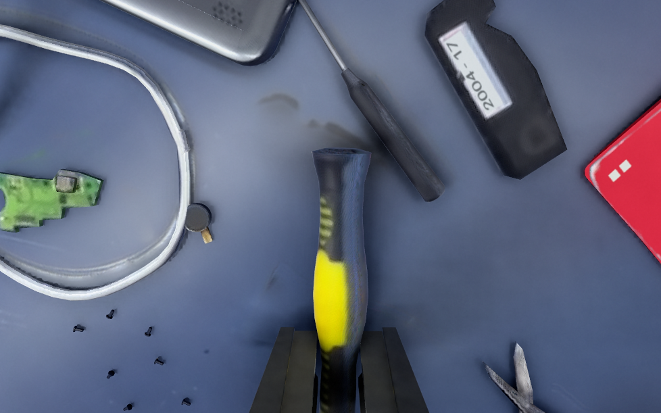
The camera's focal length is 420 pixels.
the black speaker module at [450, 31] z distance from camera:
0.131 m
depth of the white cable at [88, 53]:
0.134 m
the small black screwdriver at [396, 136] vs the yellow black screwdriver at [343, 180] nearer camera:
the yellow black screwdriver
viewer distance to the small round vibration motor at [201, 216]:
0.145 m
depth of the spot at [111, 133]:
0.143 m
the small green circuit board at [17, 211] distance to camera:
0.147 m
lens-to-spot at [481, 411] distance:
0.165 m
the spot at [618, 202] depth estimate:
0.145 m
